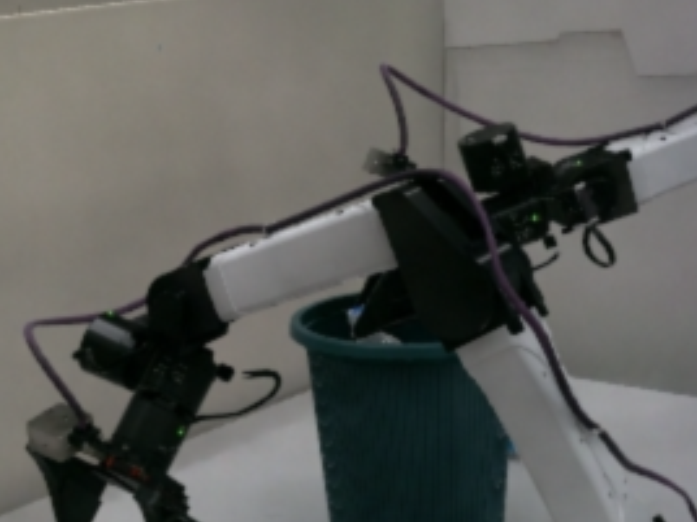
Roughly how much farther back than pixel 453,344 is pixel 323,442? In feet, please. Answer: 1.1 ft
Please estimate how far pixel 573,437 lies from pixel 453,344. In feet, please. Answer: 0.4 ft
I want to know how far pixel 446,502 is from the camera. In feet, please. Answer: 5.0 ft
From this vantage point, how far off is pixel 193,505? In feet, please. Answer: 5.9 ft
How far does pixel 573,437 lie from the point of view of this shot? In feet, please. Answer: 4.0 ft
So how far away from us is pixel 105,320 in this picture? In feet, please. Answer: 4.6 ft
